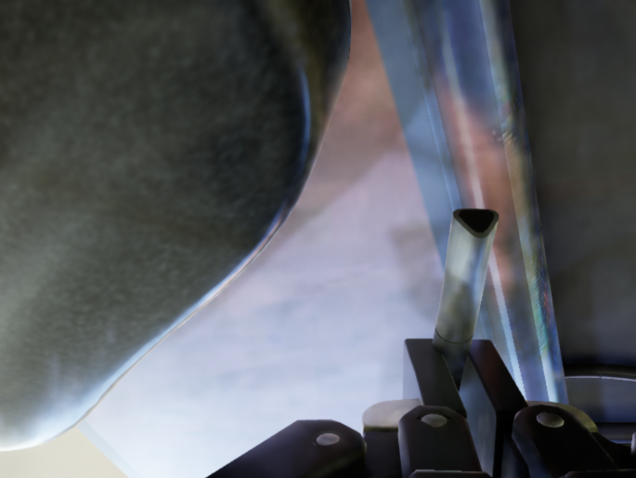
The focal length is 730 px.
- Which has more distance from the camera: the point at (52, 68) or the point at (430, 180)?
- The point at (430, 180)
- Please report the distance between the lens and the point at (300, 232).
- 0.170 metres
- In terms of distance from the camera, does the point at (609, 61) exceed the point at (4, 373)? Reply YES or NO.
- YES
